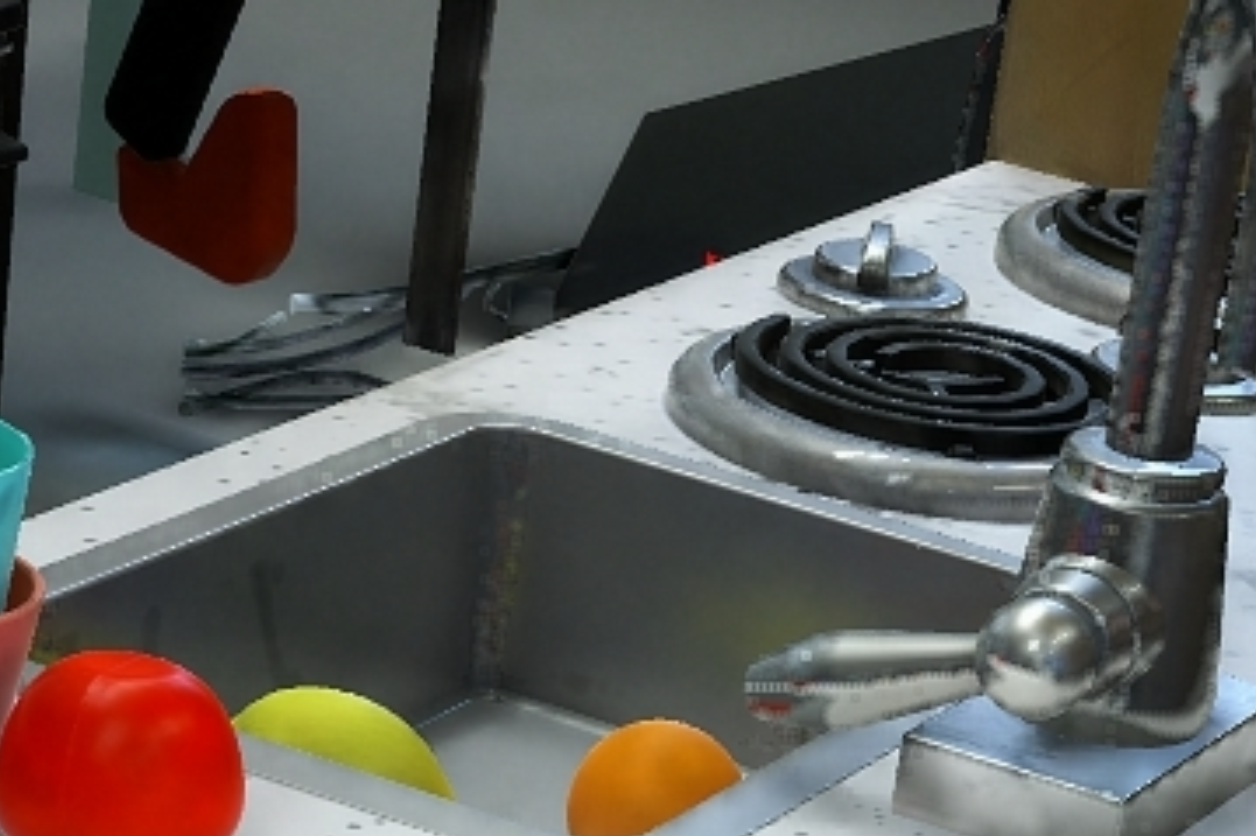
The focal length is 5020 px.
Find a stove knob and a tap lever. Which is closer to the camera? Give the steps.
Stove knob: at (890, 278), depth ≈ 138.0 cm
Tap lever: at (1026, 638), depth ≈ 99.8 cm
Compare the depths: 99.8 < 138.0
Answer: tap lever
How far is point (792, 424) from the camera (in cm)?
123.7
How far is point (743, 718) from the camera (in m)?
1.224
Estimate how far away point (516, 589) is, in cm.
124.7
